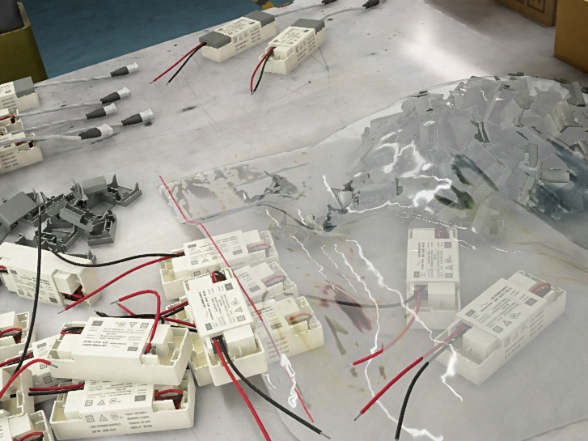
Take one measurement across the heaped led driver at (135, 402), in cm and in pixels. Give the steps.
True span ≈ 10.8 cm
Edge pixels: (52, 410), (194, 398)
Span in pixels = √((194 − 52)² + (410 − 398)²) = 143 px
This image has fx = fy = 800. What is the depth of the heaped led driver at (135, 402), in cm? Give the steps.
Depth = focal length × true span ÷ span in pixels = 800 × 10.8 ÷ 143 = 60.4 cm
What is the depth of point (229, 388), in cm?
60.2
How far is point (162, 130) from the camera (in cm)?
94.8
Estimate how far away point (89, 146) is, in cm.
95.0
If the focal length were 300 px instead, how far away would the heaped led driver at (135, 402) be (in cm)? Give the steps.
Depth = focal length × true span ÷ span in pixels = 300 × 10.8 ÷ 143 = 22.7 cm
